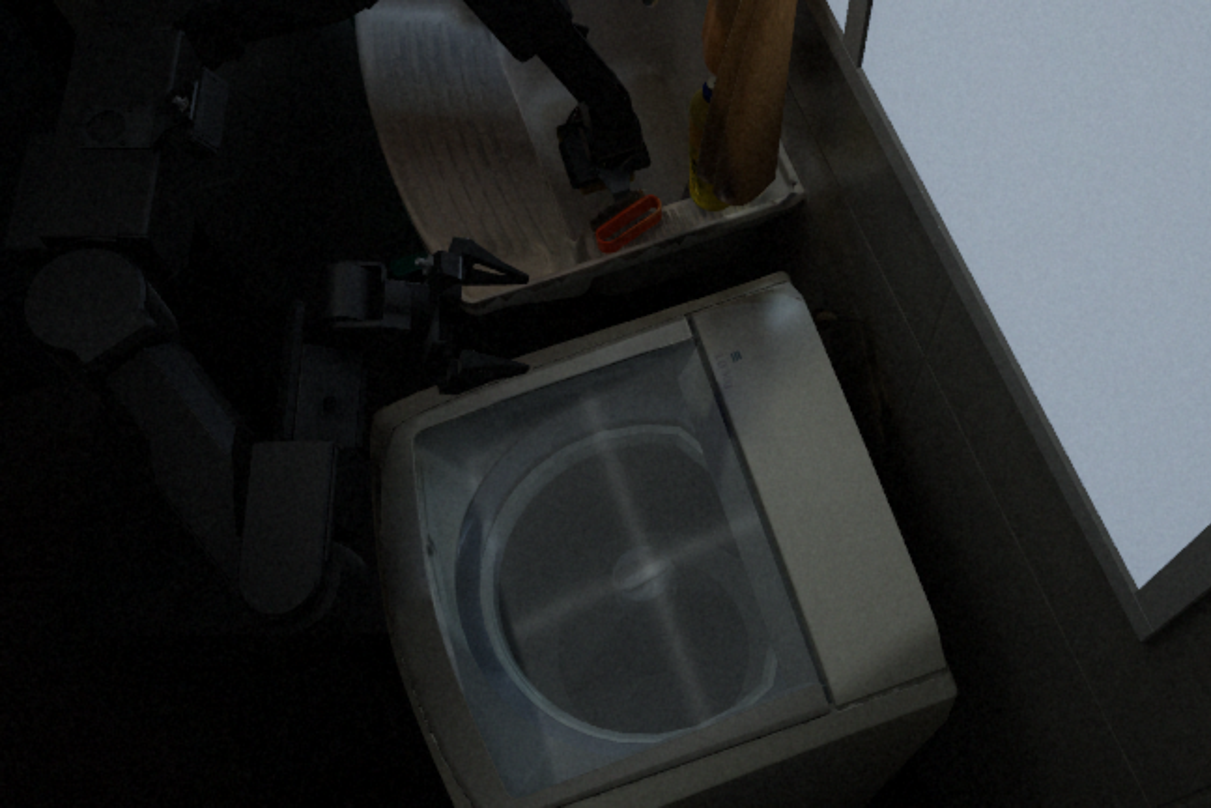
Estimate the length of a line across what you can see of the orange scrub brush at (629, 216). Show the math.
Actual span ≈ 10.0 cm
Edge pixels: (596, 239), (657, 197)
Apparent span = √((657 - 596)² + (239 - 197)²) = 74 px
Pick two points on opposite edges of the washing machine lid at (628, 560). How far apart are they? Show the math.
Actual span ≈ 43.1 cm
Edge pixels: (399, 645), (756, 513)
Apparent span = √((756 - 399)² + (645 - 513)²) = 381 px
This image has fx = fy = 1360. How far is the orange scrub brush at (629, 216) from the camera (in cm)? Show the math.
Depth = focal length · actual span / apparent span = 1360 · 10.0 / 74 = 183.8 cm
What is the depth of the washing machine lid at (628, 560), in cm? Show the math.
Depth = focal length · actual span / apparent span = 1360 · 43.1 / 381 = 153.8 cm
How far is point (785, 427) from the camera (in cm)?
155.0
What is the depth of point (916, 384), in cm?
161.5
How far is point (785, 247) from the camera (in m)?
1.99
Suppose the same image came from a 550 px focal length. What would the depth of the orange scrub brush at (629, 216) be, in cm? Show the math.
Depth = focal length · actual span / apparent span = 550 · 10.0 / 74 = 74.3 cm
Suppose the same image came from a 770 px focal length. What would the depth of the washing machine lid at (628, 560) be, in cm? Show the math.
Depth = focal length · actual span / apparent span = 770 · 43.1 / 381 = 87.1 cm
